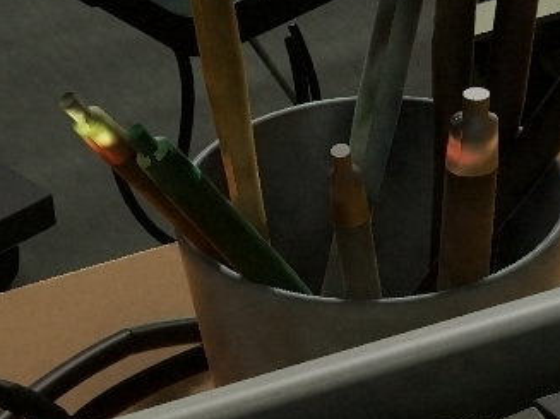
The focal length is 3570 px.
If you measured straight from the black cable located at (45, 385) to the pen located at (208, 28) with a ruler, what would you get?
3.9 in
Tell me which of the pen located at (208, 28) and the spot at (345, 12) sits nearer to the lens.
the pen located at (208, 28)
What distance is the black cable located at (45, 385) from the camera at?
29.9 in
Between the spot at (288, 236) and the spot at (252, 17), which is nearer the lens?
the spot at (288, 236)
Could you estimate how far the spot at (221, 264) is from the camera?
26.8 in
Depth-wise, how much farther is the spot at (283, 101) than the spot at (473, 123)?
83.4 in
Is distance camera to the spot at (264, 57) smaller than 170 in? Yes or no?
yes
